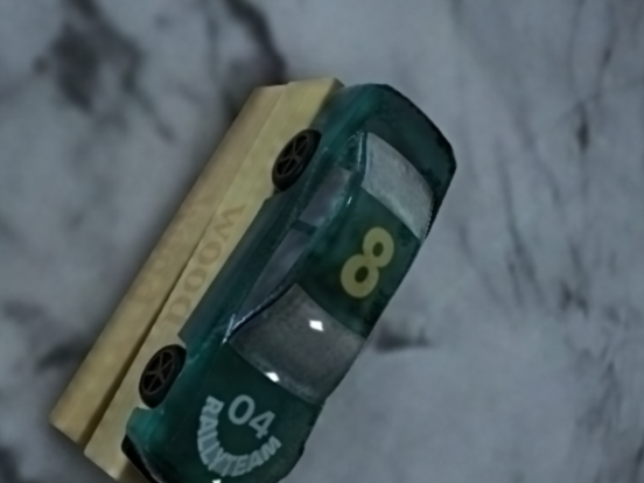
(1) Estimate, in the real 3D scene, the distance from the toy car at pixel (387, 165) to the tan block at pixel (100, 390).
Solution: roughly 61 millimeters
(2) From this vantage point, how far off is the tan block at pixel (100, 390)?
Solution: roughly 153 millimeters
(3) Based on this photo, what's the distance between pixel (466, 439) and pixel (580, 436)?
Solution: roughly 42 millimeters
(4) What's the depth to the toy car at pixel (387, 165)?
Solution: roughly 144 millimeters
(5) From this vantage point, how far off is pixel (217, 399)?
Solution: roughly 133 millimeters
